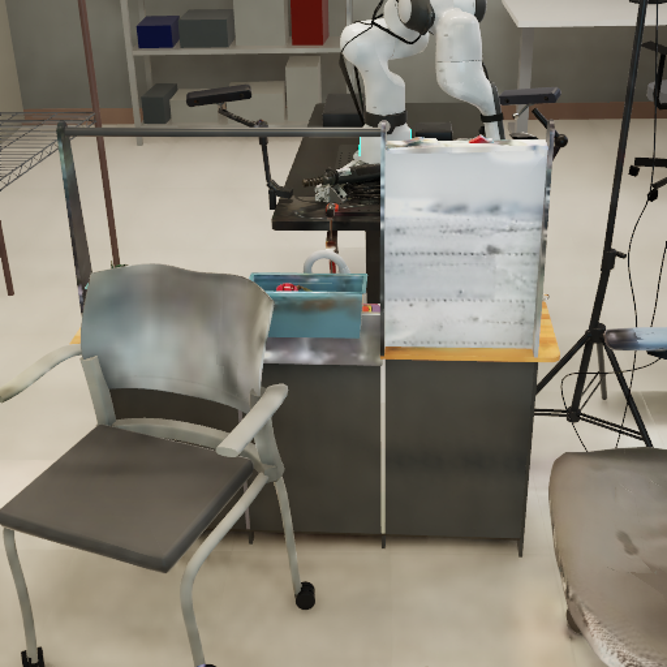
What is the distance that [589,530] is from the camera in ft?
5.95

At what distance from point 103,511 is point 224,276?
533 millimetres

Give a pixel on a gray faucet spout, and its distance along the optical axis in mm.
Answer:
(308, 265), 2236 mm

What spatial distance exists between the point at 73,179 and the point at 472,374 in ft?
3.21

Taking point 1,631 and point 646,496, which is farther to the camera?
point 1,631

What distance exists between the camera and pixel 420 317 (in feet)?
7.34

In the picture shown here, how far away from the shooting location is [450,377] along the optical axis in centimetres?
227.6

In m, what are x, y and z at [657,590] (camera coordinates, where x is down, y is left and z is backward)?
(0.429, -0.540, -1.675)

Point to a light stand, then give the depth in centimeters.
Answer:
(606, 265), 259.8 centimeters

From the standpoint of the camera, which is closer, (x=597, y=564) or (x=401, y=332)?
(x=597, y=564)

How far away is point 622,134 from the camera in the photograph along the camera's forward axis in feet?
8.02

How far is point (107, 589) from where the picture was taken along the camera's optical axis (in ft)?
7.95

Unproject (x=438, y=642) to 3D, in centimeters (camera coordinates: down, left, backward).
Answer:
(69.2, -23.5, -224.4)

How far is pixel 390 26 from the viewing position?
2.59 meters

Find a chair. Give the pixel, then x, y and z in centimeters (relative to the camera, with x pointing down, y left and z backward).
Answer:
(133, 335), at (0.4, 43.2, -216.9)

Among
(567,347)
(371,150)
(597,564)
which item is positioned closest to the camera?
(597,564)

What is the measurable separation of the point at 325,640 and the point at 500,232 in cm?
98.8

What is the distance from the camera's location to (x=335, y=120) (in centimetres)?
337.1

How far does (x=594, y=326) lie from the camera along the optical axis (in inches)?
105.71

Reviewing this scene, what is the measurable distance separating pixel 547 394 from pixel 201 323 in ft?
4.76
